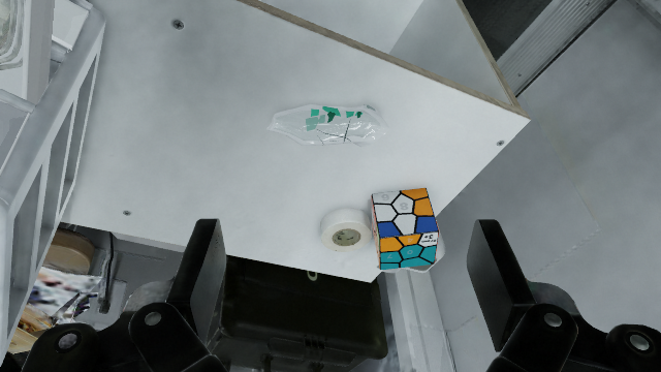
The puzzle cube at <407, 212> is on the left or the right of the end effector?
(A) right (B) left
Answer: (A)
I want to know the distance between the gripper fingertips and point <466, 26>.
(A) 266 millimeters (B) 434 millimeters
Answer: (B)
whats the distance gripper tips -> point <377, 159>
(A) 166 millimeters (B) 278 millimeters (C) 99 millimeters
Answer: (B)
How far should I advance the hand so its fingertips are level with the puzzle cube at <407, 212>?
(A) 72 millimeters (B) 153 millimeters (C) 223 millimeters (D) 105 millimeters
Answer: (C)
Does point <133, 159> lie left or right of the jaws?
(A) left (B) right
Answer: (A)
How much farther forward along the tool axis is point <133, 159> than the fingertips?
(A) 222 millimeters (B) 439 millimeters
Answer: (A)
